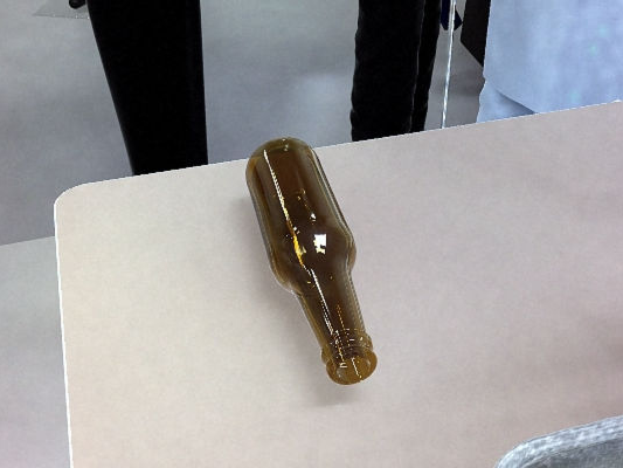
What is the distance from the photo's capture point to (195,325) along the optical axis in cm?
40.9

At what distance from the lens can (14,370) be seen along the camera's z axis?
1.490m

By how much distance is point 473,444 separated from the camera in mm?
348

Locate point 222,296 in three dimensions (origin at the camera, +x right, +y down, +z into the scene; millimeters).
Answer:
(-54, 38, 429)

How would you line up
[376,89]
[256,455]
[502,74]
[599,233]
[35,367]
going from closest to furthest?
[256,455], [599,233], [502,74], [35,367], [376,89]

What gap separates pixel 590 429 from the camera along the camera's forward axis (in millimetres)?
241

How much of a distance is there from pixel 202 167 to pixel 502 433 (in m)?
0.301

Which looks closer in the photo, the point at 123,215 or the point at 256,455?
the point at 256,455

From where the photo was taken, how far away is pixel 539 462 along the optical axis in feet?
0.791

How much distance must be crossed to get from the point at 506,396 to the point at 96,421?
0.213 metres

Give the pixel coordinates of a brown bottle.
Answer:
(300, 205)

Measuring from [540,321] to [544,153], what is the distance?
0.197 metres

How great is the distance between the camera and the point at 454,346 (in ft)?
1.310

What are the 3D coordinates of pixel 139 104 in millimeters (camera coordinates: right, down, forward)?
(-233, -175, 953)

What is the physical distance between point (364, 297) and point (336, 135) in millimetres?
1892

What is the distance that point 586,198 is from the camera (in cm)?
51.8

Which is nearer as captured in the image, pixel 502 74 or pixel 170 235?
pixel 170 235

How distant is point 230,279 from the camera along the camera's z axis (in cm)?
44.1
